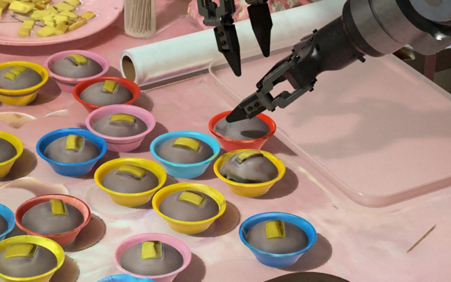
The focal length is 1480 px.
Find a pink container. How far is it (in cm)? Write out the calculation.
Position in the image: (103, 63)
Edge pixels: (43, 66), (109, 66)
Apparent size = 109 - 43 = 66 px
True size: about 7.9 cm
Depth = focal length * true size / apparent size = 1480 * 7.9 / 66 = 177.2 cm
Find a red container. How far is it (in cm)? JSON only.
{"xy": [38, 215], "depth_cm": 149.0}
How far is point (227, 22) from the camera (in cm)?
157.2
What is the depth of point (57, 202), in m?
1.505
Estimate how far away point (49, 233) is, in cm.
147.8
